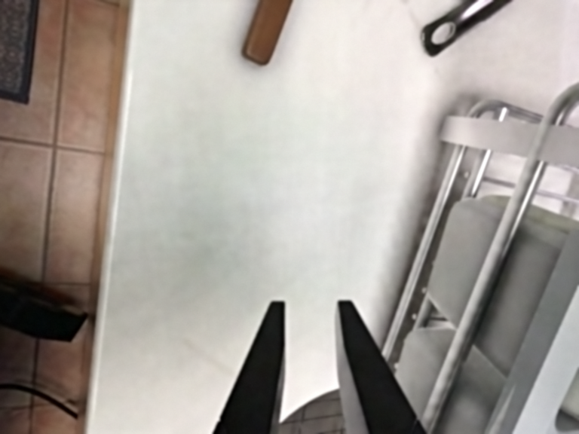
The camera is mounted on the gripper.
I need to know: is the silver wire dish rack @ <563, 138> nearer the camera than the large metal spoon @ <474, 16> is? yes
Point <461, 140>: more than 100 mm from the lens or not? yes
What's the distance to point <497, 353> from the camera position? around 180 mm
